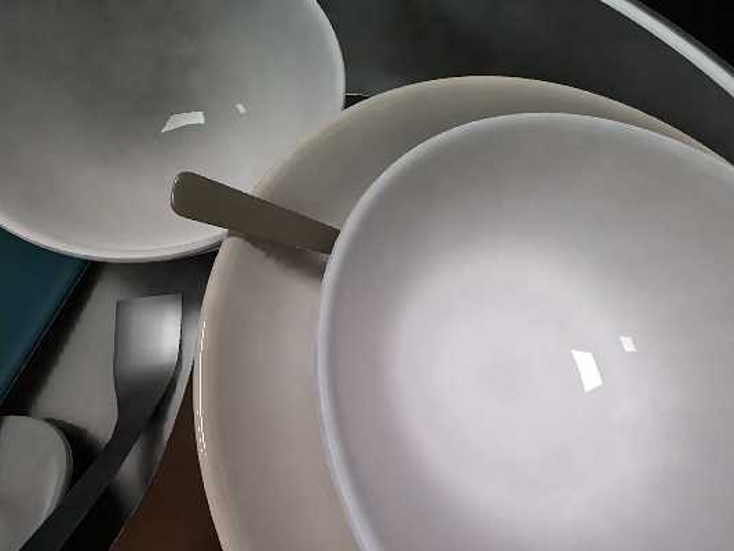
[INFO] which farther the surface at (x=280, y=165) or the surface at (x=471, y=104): the surface at (x=471, y=104)
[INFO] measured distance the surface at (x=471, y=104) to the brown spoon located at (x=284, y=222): 0.067 m
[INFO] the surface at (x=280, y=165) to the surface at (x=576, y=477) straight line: 0.111 m
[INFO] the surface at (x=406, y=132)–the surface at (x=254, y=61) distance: 0.077 m
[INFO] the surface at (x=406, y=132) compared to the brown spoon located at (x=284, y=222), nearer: the brown spoon located at (x=284, y=222)
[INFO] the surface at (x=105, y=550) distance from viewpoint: 0.096 m
